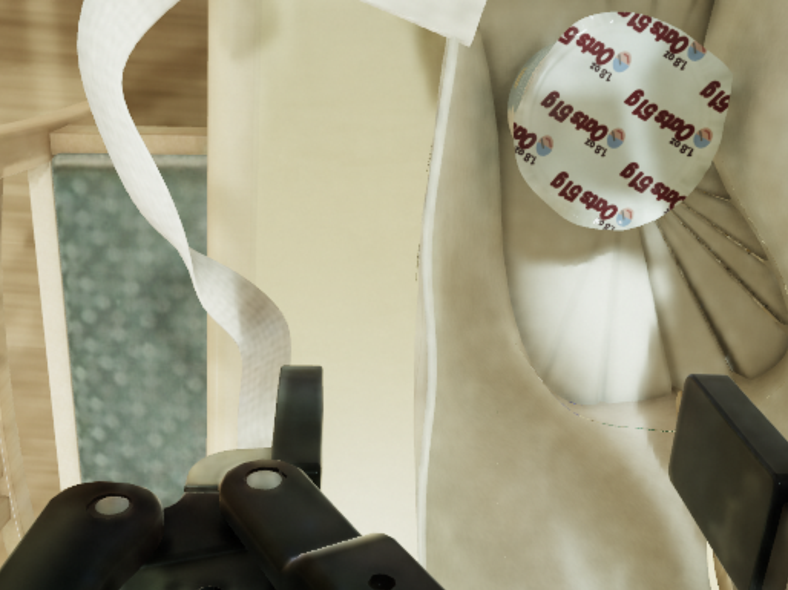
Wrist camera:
To pick up the cup at [656, 134], how wide is it across?
[A] 2.9 centimeters
[B] 1.5 centimeters
[C] 5.4 centimeters
[D] 10.1 centimeters
Answer: D
